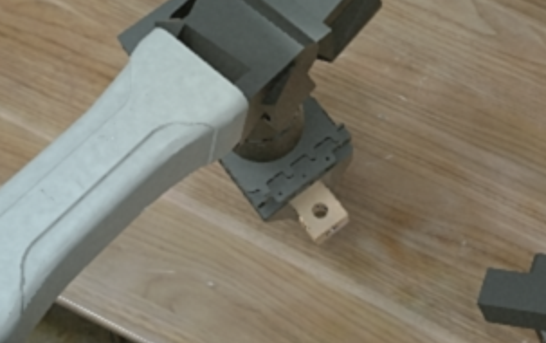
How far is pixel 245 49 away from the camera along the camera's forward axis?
643 millimetres

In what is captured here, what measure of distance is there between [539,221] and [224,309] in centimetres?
26.7

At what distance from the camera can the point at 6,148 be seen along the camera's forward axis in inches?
39.14

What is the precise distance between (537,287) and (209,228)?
33.9 centimetres

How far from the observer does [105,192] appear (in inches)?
23.39

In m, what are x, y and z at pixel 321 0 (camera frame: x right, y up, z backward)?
(0.029, 0.100, -0.709)

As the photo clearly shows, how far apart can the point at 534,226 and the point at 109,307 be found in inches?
13.68

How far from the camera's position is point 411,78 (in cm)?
101.1

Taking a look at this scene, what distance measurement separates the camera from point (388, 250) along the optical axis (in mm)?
968

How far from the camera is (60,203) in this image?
58.7 centimetres

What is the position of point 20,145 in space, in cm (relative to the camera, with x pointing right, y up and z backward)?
(-20.2, 2.1, -99.5)

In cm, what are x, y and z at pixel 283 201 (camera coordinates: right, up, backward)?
(0.8, -2.1, -83.2)

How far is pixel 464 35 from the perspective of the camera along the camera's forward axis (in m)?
1.02

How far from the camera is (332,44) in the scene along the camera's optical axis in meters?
0.72

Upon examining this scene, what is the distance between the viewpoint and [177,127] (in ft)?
2.02
